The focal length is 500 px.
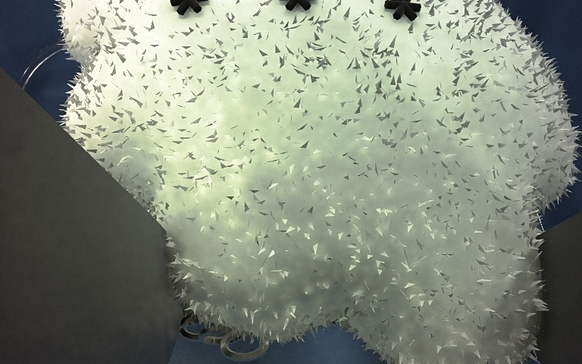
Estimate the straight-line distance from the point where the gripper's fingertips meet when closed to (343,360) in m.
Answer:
0.05

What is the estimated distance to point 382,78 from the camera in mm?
75

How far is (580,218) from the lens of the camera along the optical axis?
0.224ft

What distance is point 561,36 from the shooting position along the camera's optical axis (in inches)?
5.98

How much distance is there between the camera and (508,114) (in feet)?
0.26

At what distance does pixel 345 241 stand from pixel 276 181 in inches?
0.51

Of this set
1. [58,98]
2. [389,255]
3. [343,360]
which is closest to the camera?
[389,255]

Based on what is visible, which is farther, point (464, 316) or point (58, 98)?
point (58, 98)

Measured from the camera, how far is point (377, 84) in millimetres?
74

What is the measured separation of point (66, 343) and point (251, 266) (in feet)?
0.10

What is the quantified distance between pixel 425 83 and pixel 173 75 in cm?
3.9

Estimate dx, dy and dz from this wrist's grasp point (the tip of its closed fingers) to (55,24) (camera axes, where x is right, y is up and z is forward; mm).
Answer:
(-100, 78, 102)

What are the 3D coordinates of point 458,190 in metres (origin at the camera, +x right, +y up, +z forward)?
(0.024, -0.001, 0.072)

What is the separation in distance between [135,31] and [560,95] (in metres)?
0.07

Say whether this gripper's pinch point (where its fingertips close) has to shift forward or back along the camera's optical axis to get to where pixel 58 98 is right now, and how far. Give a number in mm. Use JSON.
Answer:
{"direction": "forward", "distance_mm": 90}

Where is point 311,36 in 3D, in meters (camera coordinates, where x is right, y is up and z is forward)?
(0.003, 0.022, 0.077)

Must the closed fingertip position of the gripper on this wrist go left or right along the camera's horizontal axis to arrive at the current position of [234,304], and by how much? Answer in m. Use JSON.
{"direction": "left", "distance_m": 0.018}

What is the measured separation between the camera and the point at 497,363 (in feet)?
0.24

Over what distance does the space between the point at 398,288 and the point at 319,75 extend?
0.109ft

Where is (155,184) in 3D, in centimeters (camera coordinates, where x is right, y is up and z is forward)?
(-2.1, 0.0, 7.9)

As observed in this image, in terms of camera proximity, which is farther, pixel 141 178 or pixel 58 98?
pixel 58 98

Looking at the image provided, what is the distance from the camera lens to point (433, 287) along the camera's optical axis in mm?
72

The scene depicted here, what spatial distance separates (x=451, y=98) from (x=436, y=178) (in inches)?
0.53

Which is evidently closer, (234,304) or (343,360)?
(234,304)

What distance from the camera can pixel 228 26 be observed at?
3.08 inches

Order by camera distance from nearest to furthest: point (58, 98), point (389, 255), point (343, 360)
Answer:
point (389, 255) < point (343, 360) < point (58, 98)

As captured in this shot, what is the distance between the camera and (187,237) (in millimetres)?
74
